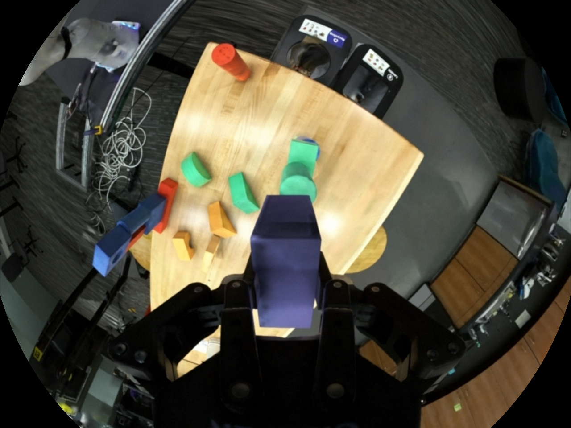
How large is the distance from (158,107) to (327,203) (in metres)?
1.476

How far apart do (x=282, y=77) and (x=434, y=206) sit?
1860mm

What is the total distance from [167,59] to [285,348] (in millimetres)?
1029

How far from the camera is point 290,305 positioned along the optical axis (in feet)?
0.395

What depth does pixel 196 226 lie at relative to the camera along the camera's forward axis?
0.523 meters

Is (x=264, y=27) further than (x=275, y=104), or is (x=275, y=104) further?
(x=264, y=27)

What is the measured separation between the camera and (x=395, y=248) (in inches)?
69.21

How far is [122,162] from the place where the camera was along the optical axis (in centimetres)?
130.1

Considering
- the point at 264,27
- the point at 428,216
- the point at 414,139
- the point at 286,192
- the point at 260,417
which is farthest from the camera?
the point at 428,216

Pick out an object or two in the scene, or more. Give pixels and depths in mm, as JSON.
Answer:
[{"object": "long red block", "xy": [171, 187], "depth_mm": 433}, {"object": "blue block", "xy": [104, 252], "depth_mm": 241}, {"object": "purple block", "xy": [290, 253], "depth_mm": 105}, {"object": "orange triangle block", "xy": [218, 218], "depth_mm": 474}]

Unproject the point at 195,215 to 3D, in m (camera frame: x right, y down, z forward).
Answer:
(-0.240, 0.004, 0.508)

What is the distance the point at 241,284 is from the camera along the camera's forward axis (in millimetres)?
93

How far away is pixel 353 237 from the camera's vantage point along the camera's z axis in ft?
1.774

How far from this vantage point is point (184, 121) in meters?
0.402

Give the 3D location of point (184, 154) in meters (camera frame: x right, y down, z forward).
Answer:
(-0.242, -0.143, 0.437)

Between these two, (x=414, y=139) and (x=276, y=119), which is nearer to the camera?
(x=276, y=119)

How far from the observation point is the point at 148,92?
3.669 ft

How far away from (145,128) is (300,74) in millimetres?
1478
